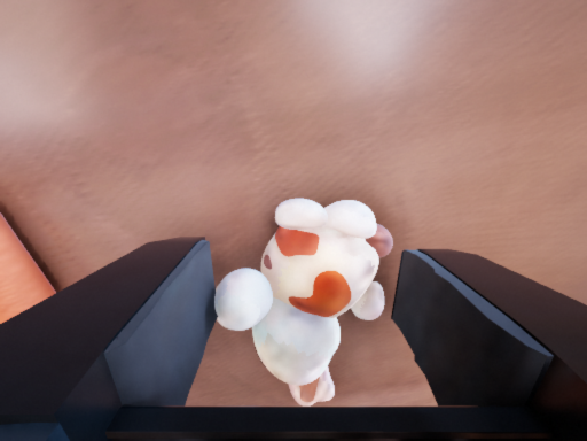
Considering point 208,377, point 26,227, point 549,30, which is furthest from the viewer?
point 208,377

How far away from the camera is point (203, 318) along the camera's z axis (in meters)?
0.063

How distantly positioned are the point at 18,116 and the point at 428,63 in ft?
0.406

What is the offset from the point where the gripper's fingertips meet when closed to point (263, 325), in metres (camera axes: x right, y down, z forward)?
(-0.012, 0.015, 0.004)

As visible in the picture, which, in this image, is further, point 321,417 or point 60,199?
point 60,199

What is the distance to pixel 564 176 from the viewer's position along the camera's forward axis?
8.9 centimetres

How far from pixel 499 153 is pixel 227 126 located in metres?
0.087

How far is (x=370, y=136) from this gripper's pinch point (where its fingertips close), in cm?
4.8

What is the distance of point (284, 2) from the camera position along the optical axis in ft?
0.237

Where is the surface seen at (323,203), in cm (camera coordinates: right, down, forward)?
(1.0, -0.6, 9.2)

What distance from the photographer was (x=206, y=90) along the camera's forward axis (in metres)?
0.080

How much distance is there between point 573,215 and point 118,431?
13.7cm

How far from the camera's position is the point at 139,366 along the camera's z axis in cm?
3.6

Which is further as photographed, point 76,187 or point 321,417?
point 76,187

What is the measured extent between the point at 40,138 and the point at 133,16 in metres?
0.048

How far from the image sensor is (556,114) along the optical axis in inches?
3.25

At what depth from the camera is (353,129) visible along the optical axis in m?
0.084

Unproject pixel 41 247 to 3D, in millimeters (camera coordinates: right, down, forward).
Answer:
(-92, 10, 98)

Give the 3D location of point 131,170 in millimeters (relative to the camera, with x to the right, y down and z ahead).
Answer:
(-53, -16, 88)

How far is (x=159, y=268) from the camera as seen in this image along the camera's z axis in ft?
0.165

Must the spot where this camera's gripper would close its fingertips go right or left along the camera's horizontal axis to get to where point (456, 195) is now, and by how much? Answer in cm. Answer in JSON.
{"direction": "right", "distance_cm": 5.2}

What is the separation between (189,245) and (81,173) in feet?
0.189

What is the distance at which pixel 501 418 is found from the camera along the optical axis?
3.3cm

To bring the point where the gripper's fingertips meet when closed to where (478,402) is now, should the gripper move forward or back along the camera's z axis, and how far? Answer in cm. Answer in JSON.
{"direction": "back", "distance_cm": 3.1}

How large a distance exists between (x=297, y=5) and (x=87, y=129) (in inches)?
2.85

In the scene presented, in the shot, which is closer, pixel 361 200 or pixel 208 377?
pixel 361 200

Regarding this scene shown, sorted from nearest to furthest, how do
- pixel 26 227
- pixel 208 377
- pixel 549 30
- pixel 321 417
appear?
1. pixel 321 417
2. pixel 549 30
3. pixel 26 227
4. pixel 208 377
